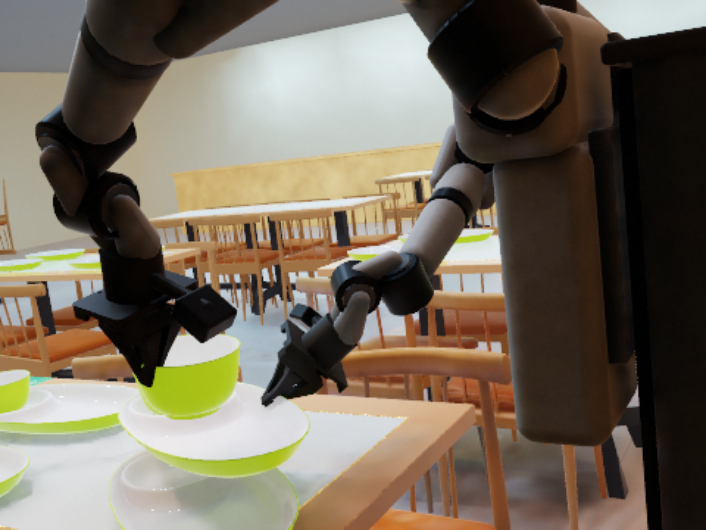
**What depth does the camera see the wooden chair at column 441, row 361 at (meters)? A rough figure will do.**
1.50

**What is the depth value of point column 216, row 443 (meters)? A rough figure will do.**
0.95

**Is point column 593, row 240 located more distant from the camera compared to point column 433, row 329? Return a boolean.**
false

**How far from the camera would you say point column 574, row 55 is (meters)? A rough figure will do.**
0.71

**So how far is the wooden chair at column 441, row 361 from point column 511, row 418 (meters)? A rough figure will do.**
0.72

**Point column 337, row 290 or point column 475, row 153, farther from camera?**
point column 337, row 290

